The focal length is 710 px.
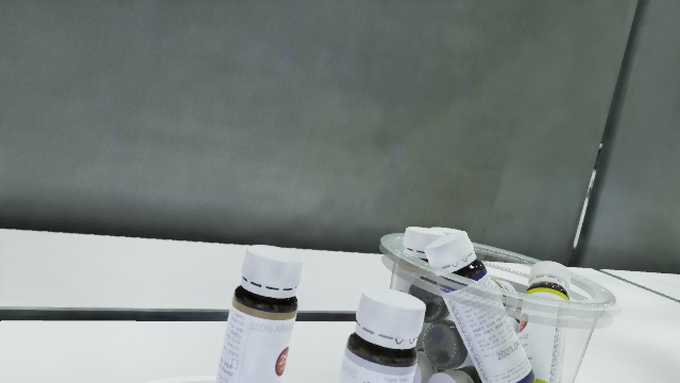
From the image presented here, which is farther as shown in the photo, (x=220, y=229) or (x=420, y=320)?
(x=220, y=229)

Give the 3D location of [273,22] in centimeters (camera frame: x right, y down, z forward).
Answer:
(-5.7, -14.4, 60.7)

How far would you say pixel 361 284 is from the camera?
22.02 inches

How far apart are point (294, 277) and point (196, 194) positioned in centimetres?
37.1

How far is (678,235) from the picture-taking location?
100.4cm

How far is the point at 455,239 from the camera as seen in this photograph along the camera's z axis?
1.067 feet

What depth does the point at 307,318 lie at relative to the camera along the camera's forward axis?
1.534ft

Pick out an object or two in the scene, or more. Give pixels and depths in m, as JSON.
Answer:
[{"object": "white bottle", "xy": [265, 325], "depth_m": 0.249}]

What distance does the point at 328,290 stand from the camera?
0.522 meters

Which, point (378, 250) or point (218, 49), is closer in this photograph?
point (218, 49)

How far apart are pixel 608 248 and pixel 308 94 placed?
50.1cm

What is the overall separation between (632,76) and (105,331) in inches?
28.81

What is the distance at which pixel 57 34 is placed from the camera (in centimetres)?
52.0

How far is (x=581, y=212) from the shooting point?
2.887ft

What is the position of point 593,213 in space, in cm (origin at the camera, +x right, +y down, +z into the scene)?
(32.0, 2.7, 89.5)

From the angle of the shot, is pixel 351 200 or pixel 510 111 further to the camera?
pixel 510 111

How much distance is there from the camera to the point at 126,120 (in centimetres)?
56.1

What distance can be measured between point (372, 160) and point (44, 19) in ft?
1.047
